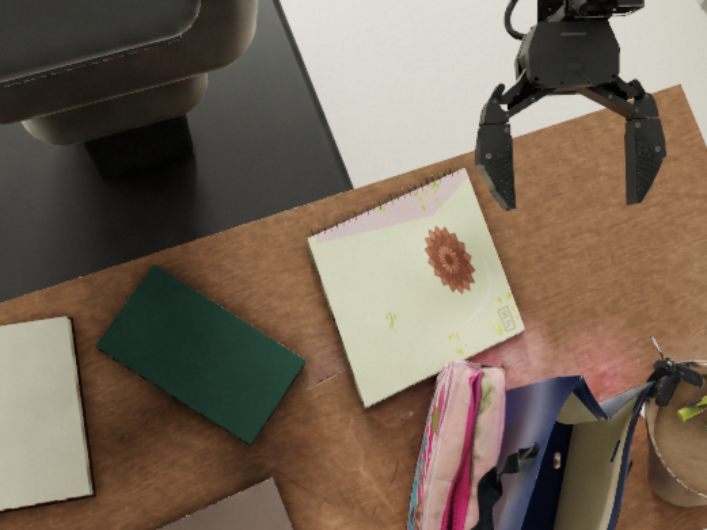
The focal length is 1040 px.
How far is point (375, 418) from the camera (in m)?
1.14
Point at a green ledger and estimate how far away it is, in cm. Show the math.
Location: (192, 369)
Edge pixels: (123, 305), (279, 403)
Apparent size = √((279 − 123)² + (403 − 305)²) = 184 px
Real size ≈ 19.7 cm
Depth = focal length × real size / apparent size = 1040 × 19.7 / 184 = 111.3 cm
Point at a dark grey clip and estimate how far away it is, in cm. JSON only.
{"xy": [660, 391], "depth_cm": 103.4}
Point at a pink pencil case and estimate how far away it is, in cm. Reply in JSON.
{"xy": [436, 521], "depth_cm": 101.8}
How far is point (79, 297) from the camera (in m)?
1.13
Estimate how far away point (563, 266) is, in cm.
120.1
